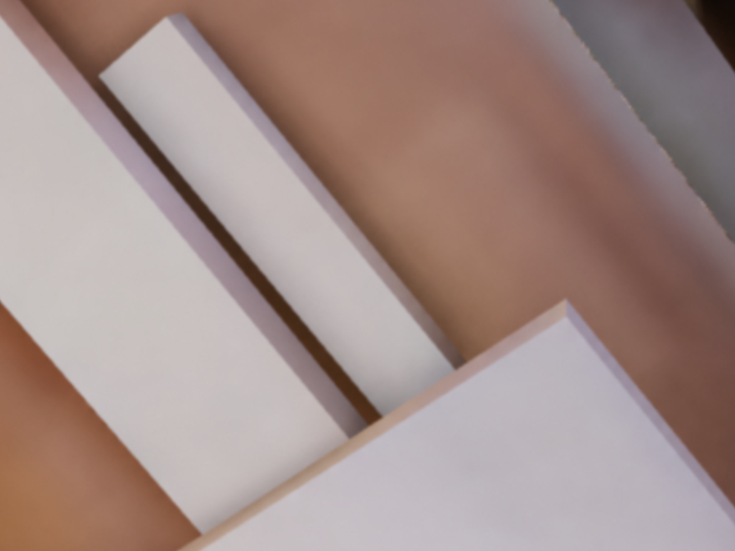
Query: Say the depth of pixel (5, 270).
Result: 305 mm.
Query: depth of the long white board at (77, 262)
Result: 297 mm.
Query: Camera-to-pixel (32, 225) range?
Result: 296 mm.
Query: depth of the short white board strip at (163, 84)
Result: 289 mm.
